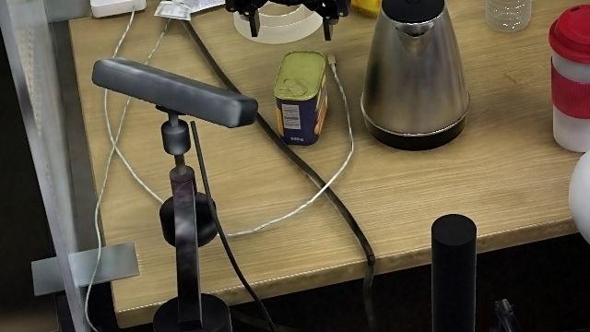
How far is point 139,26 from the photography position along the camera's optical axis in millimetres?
2068

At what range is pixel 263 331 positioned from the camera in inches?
106.42

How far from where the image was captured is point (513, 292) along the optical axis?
2730 mm

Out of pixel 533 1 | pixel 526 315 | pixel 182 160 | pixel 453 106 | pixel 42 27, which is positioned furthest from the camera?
pixel 526 315

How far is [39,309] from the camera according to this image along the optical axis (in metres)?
1.659

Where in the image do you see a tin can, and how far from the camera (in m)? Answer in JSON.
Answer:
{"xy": [306, 124], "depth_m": 1.813}

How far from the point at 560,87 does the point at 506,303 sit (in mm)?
282

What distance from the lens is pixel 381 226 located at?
1718mm

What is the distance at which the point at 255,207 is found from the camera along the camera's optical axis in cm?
175.9

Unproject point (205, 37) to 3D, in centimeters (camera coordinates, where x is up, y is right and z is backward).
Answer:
(18.5, -12.9, -203.6)

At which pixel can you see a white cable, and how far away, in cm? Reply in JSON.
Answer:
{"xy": [332, 61], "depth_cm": 196.1}

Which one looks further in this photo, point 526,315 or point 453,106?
point 526,315

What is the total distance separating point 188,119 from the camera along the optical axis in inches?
74.76

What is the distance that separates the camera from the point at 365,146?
6.008 feet

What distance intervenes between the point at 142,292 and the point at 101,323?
3.657 feet

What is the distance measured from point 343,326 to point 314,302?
85mm

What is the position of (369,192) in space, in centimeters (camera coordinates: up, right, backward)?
(-3.3, 9.3, -176.5)

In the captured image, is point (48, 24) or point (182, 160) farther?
point (48, 24)

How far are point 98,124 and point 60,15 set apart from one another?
26.9cm
